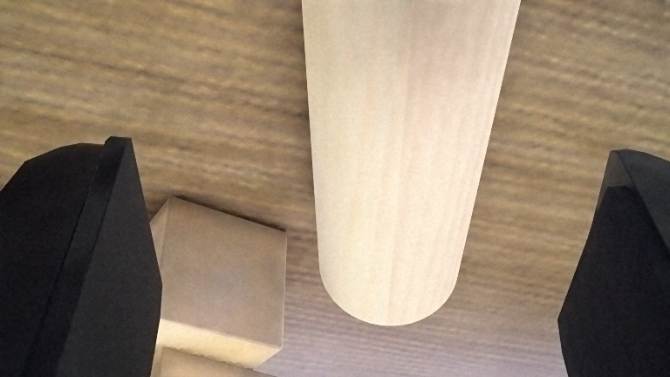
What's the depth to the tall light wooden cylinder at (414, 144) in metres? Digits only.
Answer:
0.111
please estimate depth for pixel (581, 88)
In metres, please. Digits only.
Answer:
0.146
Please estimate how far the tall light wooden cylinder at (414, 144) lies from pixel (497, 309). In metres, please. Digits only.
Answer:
0.121
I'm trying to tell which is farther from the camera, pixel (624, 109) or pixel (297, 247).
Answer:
pixel (297, 247)
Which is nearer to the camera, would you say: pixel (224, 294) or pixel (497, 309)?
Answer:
pixel (224, 294)
